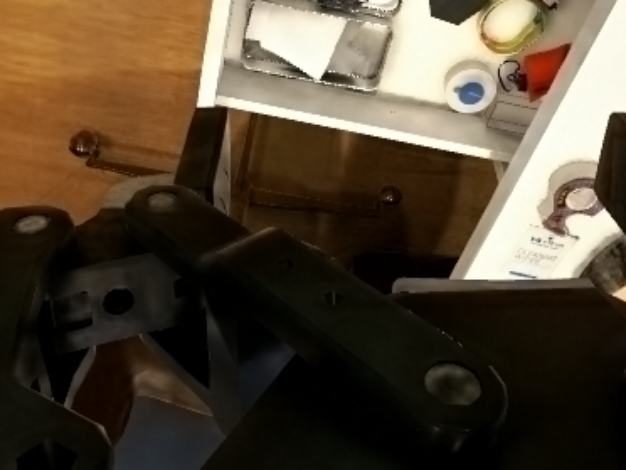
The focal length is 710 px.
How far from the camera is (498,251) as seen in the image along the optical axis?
757 mm

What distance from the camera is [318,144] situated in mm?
1608

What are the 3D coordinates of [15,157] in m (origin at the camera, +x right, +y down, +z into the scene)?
(-0.690, -0.186, 1.669)

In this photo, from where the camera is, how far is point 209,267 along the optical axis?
0.095 meters

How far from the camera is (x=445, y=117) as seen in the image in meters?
0.791

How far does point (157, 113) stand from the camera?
5.128 ft

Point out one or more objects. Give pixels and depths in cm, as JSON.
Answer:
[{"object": "purple tape dispenser", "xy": [586, 199], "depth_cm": 67.8}, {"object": "white angular sheet", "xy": [295, 34], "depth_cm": 72.1}]

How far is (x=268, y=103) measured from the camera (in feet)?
2.425

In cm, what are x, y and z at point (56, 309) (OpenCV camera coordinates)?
(-3.9, 1.1, 11.1)

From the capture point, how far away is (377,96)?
79.1 centimetres

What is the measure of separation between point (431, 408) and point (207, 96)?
2.128 feet

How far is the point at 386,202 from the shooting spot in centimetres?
165.5
